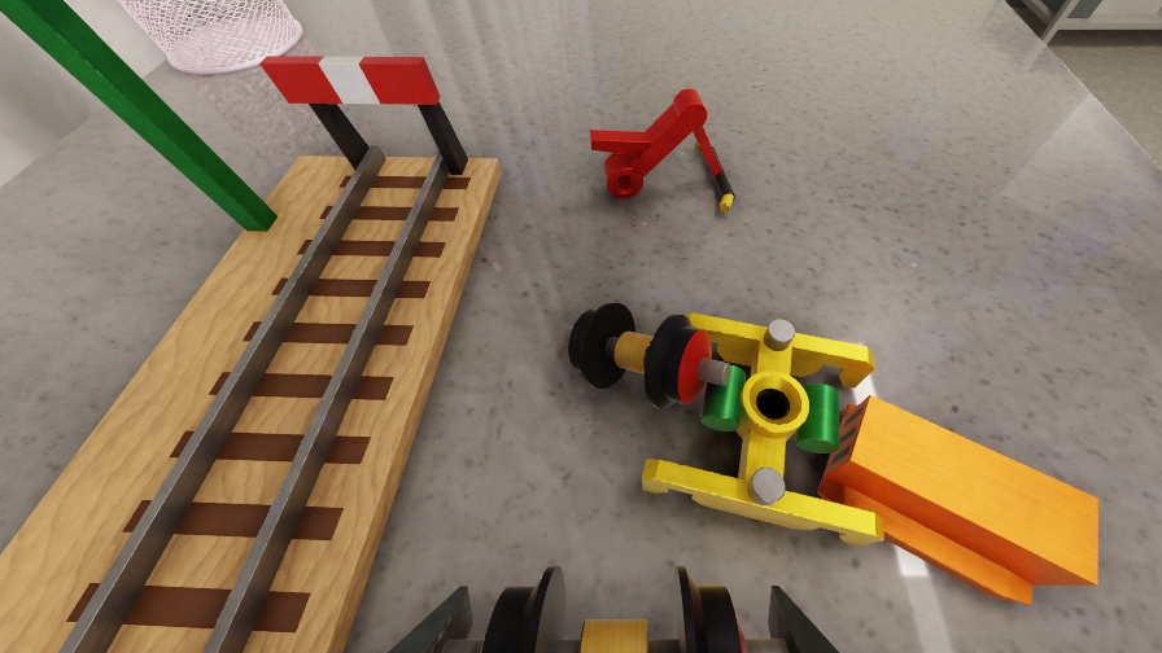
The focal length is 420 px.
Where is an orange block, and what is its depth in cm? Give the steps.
Position in the image: (911, 486)
Edges: (938, 568), (992, 450)
Span in the image = √((992 - 938)² + (568 - 450)²) = 130 px
True span ≈ 3.8 cm
Distance = focal length × true span / span in the image = 420 × 3.8 / 130 = 12.3 cm
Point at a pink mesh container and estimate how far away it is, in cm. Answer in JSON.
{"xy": [265, 30], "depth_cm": 30.9}
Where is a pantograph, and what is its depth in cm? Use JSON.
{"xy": [672, 128], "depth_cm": 18.2}
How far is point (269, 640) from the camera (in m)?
0.11
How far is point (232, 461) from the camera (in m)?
0.14
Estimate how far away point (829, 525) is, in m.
0.11
